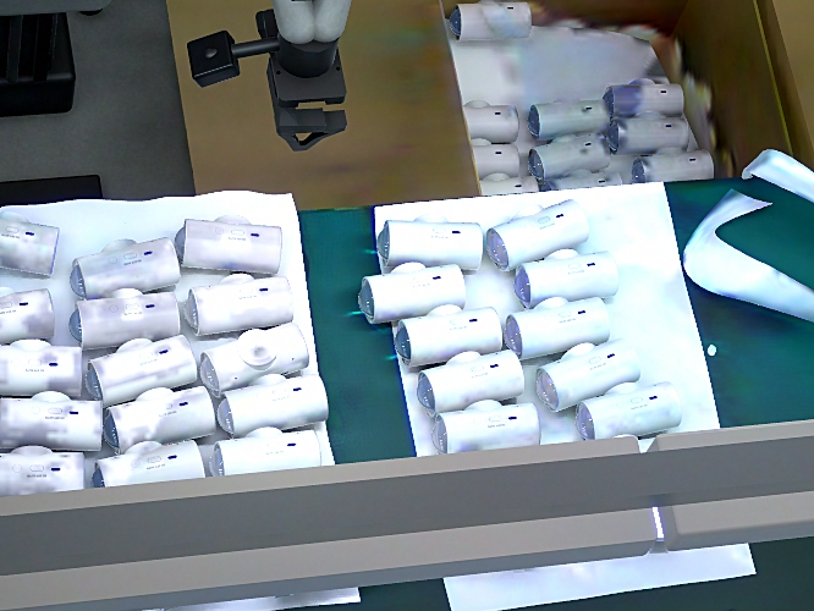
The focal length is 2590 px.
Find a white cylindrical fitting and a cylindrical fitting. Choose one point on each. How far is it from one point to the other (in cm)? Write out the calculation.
White cylindrical fitting: pixel (430, 335), depth ≈ 256.0 cm
Cylindrical fitting: pixel (655, 128), depth ≈ 335.4 cm
Gap in the image plane ≈ 39.1 cm
Depth gap = 335.4 − 256.0 = 79.4 cm
Distance = √(gap in the image plane² + depth gap²) = √(39.1² + 79.4²) = 88.5 cm
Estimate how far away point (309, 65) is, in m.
2.409
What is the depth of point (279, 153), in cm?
304.2
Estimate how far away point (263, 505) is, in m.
1.302
